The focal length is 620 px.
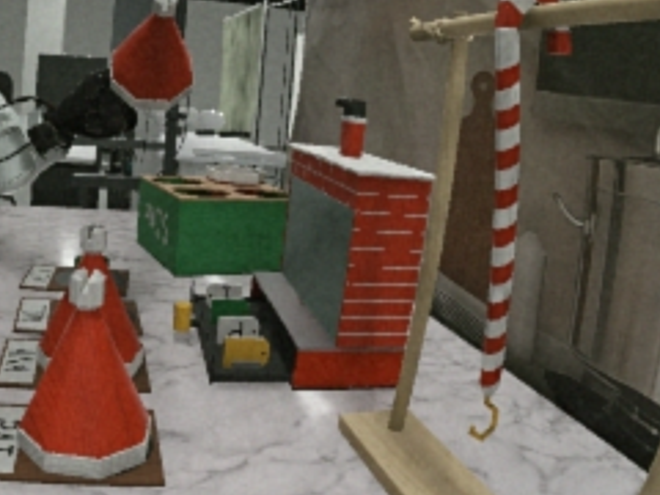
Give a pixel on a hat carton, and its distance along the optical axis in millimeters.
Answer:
(254, 235), 1009 millimeters

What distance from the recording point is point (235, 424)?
1.794ft

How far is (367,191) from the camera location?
59.9 centimetres

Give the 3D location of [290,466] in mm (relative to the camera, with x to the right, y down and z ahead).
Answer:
(-28, 181, 495)

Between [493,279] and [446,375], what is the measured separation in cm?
35.7

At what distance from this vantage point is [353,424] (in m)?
0.547

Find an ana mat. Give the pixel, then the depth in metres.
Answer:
[23,350], 0.599 metres

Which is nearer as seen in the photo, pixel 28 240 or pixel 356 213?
pixel 356 213

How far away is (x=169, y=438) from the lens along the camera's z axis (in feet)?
1.653

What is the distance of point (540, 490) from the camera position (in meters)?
0.494

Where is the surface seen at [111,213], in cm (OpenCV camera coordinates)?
(-49.6, -7.6, 135.0)

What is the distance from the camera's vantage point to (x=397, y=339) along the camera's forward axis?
65.1cm

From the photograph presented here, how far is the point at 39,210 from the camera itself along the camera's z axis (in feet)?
4.203

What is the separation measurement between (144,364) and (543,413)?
0.432 metres

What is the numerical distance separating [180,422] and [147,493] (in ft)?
0.375

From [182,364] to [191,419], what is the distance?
119 millimetres

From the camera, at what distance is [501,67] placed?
0.352 m
